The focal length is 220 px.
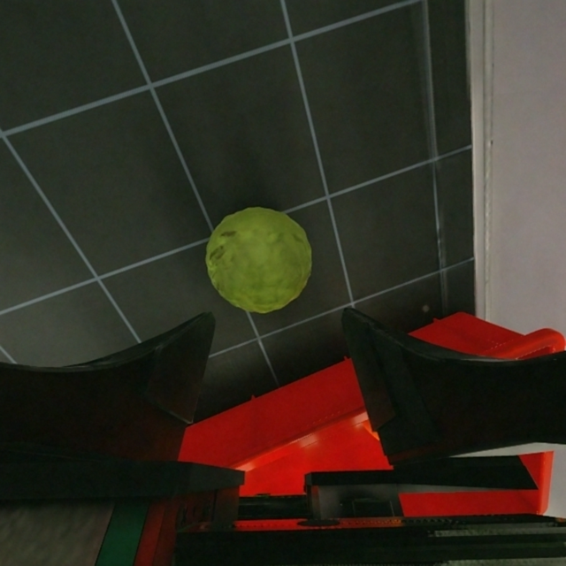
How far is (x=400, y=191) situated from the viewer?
0.670ft

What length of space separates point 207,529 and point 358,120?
234mm

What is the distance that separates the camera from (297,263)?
14.2cm

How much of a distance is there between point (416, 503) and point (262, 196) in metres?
0.455

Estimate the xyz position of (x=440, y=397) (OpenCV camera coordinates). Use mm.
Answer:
(45, 33, 64)

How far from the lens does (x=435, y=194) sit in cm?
21.0

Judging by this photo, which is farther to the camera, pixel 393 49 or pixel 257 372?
pixel 257 372

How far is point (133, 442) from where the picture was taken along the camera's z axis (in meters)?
0.074

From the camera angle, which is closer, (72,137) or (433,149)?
(72,137)

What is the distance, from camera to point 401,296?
24.1 centimetres

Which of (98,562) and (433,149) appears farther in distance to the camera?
(433,149)

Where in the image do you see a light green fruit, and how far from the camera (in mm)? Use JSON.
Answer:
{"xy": [269, 244], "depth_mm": 131}

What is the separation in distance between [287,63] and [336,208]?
0.110 m

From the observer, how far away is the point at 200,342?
124mm

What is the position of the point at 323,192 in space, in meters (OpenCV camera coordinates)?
(0.035, -0.079, 0.195)

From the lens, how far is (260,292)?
0.139m

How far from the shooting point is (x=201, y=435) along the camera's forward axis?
0.754ft

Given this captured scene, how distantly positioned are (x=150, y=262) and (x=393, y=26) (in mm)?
262
